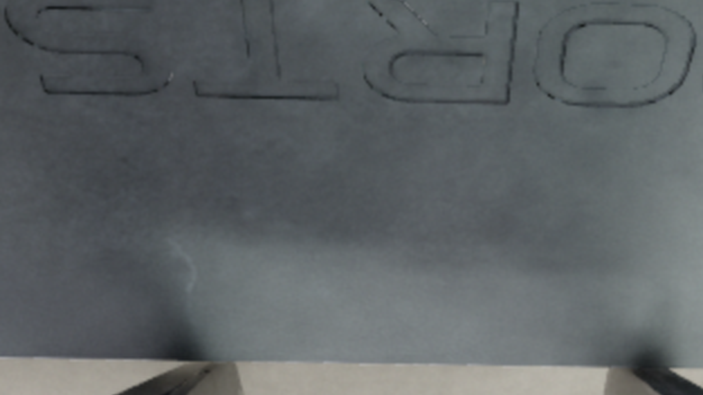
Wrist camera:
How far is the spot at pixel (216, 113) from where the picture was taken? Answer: 85 millimeters
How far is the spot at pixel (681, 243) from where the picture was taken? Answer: 92 millimeters
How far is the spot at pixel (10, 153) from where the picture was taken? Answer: 91 millimeters
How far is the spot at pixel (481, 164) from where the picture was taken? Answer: 87 millimeters
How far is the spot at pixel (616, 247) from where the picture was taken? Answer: 94 millimeters
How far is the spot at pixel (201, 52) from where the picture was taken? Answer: 80 millimeters
